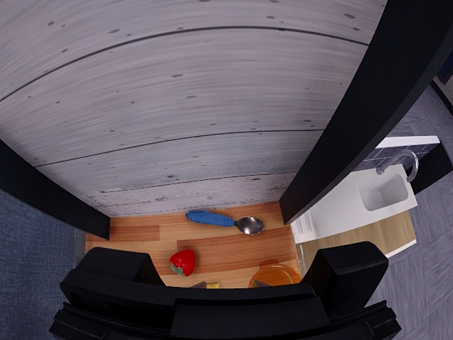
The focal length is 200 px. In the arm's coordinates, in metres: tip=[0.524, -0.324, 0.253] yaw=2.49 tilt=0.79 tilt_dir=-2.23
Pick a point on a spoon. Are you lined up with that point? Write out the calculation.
Spoon: pixel (205, 218)
Spot straight below the gripper: (227, 276)
Error right in the picture ≈ -0.036 m
Error up in the picture ≈ 0.097 m
Picture right, in the arm's axes = (cos(yaw), sin(yaw)) = (cos(2.49), sin(2.49)) = (-0.795, 0.606)
Picture up, in the arm's axes = (-sin(yaw), cos(yaw)) = (-0.606, -0.795)
Move = error right × picture right + error up × picture up = -0.036 × (-0.795, 0.606) + 0.097 × (-0.606, -0.795) = (-0.030, -0.099) m
Goal = tip + move = (0.524, -0.324) + (-0.030, -0.099) = (0.494, -0.423) m
Length of the move = √((-0.030)² + (-0.099)²) = 0.103 m
Lined up (within 0.02 m)? 0.103 ≥ 0.02, so no
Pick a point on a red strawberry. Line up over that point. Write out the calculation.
Red strawberry: pixel (182, 268)
Spot straight below the gripper: (227, 276)
Error right in the picture ≈ -0.069 m
Error up in the picture ≈ 0.013 m
Picture right, in the arm's axes = (cos(yaw), sin(yaw)) = (cos(2.49), sin(2.49)) = (-0.795, 0.606)
Picture up, in the arm's axes = (-sin(yaw), cos(yaw)) = (-0.606, -0.795)
Move = error right × picture right + error up × picture up = -0.069 × (-0.795, 0.606) + 0.013 × (-0.606, -0.795) = (0.047, -0.052) m
Goal = tip + move = (0.524, -0.324) + (0.047, -0.052) = (0.571, -0.376) m
Length of the move = √(0.047² + (-0.052)²) = 0.070 m
Already lined up (within 0.02 m)? 0.070 ≥ 0.02, so no
